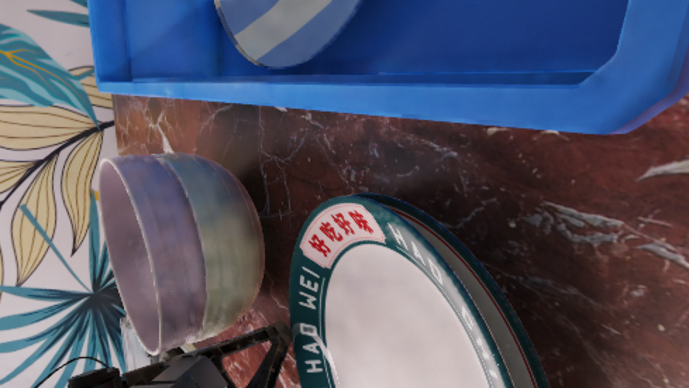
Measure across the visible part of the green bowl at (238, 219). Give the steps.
Actual size: about 13.0 cm
Edges: (200, 156), (232, 325)
Size in the image = sqrt((232 - 200)^2 + (325 - 156)^2) = 172 px
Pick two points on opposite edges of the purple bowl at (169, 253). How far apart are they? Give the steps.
Actual size: about 14.1 cm
Edges: (130, 154), (179, 347)
Size in the image = sqrt((179 - 130)^2 + (347 - 154)^2) = 199 px
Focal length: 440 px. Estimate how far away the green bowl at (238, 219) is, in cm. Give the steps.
Depth = focal length * actual size / size in the image = 440 * 13.0 / 172 = 33.3 cm
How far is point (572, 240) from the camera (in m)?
0.174
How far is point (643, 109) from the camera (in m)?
0.069
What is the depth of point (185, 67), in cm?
36.3
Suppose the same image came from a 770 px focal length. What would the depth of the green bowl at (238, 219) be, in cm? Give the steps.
Depth = focal length * actual size / size in the image = 770 * 13.0 / 172 = 58.2 cm
